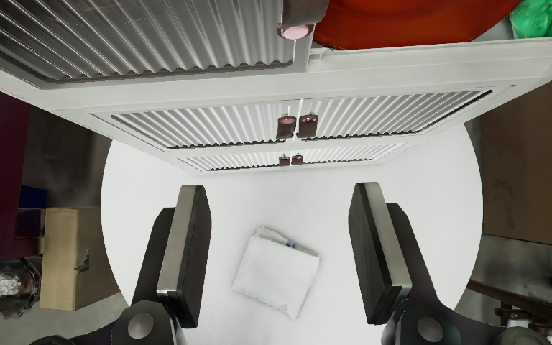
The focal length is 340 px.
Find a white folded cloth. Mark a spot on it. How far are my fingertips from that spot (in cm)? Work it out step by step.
Where the fingertips would meet: at (281, 193), depth ≈ 11.3 cm
White folded cloth: at (289, 282), depth ≈ 77.5 cm
Forward = object depth - fingertip depth = 77.5 - 11.3 = 66.2 cm
Right of the fingertips ≈ 2.8 cm
Down from the fingertips ≈ 24.3 cm
Distance = √(forward² + right² + down²) = √(66.2² + 2.8² + 24.3²) = 70.6 cm
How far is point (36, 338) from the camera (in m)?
1.499
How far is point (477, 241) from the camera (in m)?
0.799
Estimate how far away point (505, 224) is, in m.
1.371
